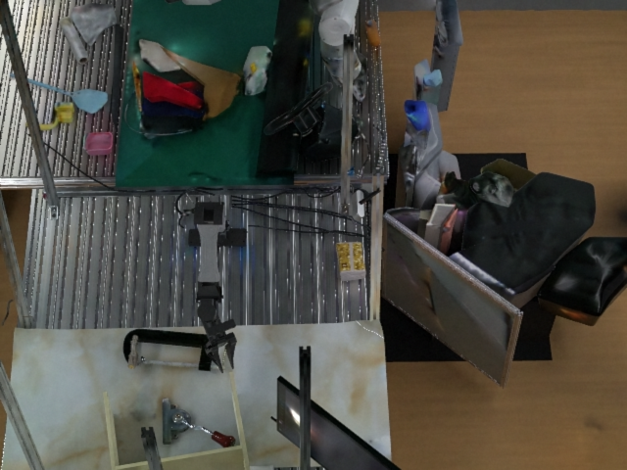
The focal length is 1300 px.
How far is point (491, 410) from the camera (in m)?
4.945
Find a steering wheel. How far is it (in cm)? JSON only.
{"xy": [315, 128], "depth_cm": 462.2}
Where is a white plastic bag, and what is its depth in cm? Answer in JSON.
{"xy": [261, 71], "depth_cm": 489.0}
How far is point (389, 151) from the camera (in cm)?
560.7
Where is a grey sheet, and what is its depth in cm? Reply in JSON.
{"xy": [94, 19], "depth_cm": 504.7}
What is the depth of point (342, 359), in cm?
422.6
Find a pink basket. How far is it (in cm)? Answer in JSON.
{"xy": [92, 144], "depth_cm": 474.1}
